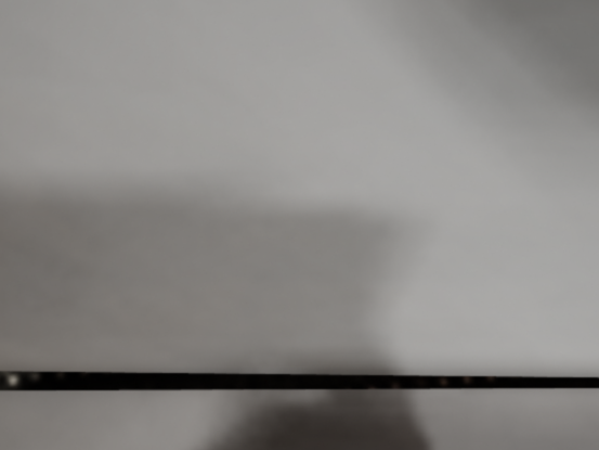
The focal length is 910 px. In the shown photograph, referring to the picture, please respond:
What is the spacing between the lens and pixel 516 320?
11.3 cm

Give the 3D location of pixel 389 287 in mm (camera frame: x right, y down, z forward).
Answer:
(10, 7, 105)

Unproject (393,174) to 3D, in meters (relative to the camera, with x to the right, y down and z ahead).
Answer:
(0.009, -0.005, 0.083)

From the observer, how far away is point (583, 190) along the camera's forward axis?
3.34 inches

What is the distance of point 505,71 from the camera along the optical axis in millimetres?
69

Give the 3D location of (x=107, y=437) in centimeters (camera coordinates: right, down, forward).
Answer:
(-2.7, 3.0, 13.0)

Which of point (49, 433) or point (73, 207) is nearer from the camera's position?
point (73, 207)

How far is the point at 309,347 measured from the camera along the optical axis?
4.83 inches

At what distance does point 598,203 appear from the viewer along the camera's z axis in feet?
0.285

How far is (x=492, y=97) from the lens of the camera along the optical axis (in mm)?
72

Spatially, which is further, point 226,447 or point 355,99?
point 226,447

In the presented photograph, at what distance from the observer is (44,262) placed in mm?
101

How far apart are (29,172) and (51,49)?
0.062ft

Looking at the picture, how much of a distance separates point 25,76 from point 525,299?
2.50 inches

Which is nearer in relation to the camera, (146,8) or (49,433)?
(146,8)

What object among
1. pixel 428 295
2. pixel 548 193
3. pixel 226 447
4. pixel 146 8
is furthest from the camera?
pixel 226 447

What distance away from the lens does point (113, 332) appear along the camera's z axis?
11.9 centimetres

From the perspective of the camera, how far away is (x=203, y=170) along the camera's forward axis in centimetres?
8.3

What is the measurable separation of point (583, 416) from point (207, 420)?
0.053 m

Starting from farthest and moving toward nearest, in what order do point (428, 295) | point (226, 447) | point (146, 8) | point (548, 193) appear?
point (226, 447) > point (428, 295) > point (548, 193) > point (146, 8)

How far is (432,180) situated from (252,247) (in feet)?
0.074

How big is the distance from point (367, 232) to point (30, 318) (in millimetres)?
48

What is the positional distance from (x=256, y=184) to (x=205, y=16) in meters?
0.024
